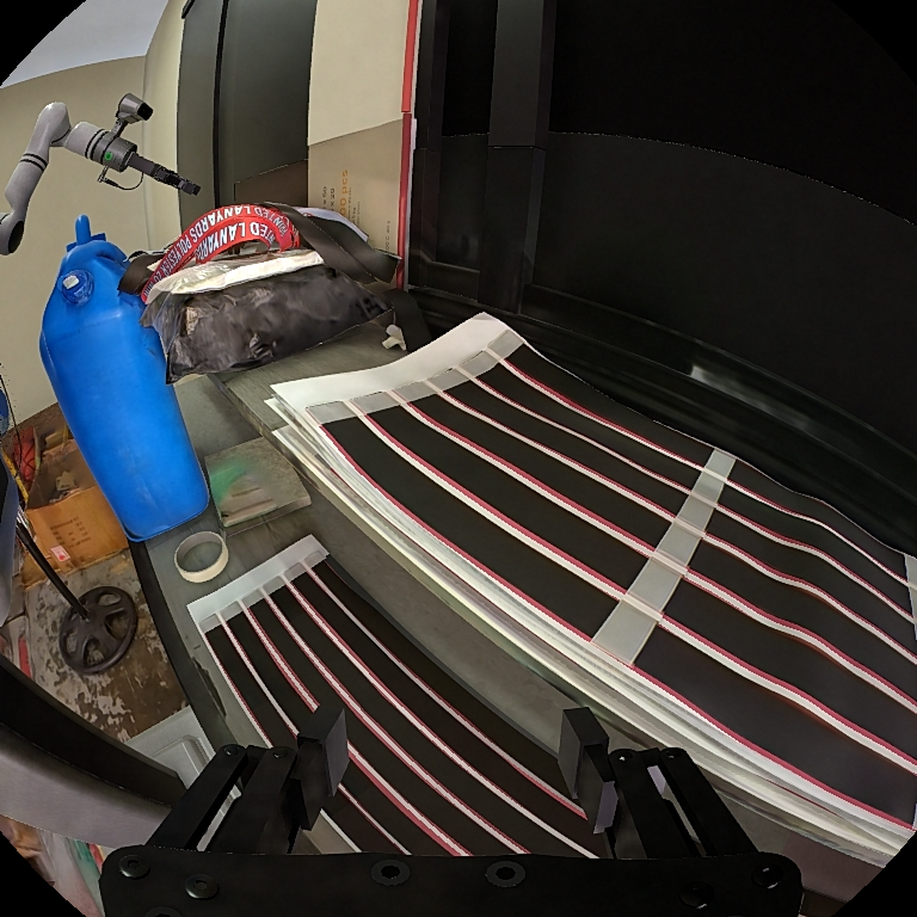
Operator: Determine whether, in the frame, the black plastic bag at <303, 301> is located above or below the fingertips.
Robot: Above.
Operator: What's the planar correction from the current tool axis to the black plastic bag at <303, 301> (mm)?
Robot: Left: 152 mm and up: 260 mm.
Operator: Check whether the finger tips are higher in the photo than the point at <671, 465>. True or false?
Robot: False.
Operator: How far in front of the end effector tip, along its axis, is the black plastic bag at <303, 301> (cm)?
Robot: 24.7 cm.
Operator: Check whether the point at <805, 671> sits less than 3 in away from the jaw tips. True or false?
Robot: False.
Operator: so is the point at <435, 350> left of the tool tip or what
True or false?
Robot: True.
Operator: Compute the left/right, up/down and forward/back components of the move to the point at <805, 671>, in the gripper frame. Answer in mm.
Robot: Right: 147 mm, down: 14 mm and forward: 26 mm.
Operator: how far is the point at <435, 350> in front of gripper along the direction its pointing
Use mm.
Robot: 226 mm.
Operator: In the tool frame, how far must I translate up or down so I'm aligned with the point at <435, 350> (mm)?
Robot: Up: 193 mm.
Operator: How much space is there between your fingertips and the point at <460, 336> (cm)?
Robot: 31.5 cm.
